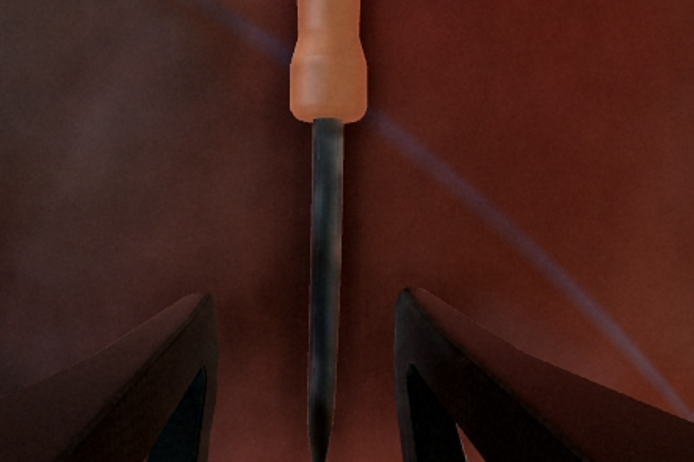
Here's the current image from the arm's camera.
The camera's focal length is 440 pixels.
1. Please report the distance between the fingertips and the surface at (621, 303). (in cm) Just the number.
9.0
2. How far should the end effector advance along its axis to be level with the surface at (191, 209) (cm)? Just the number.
1.8
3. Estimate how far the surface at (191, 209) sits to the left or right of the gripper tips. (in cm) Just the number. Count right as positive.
-2.4
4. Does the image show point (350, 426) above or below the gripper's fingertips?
below
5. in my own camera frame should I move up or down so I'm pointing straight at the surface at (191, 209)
up
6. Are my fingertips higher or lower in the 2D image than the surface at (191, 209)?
lower
